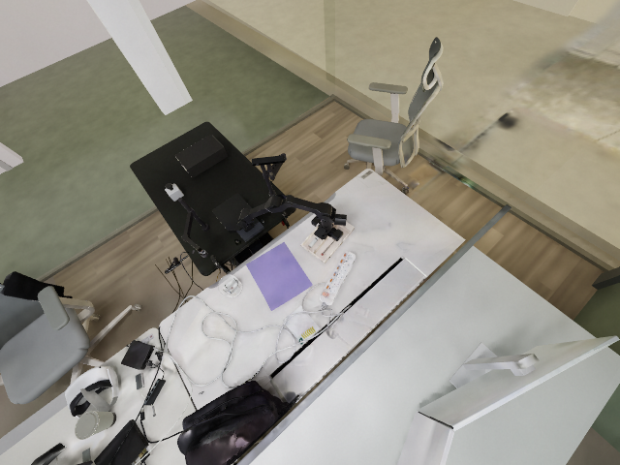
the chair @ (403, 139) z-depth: 194 cm
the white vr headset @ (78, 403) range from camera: 119 cm
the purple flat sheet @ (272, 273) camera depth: 146 cm
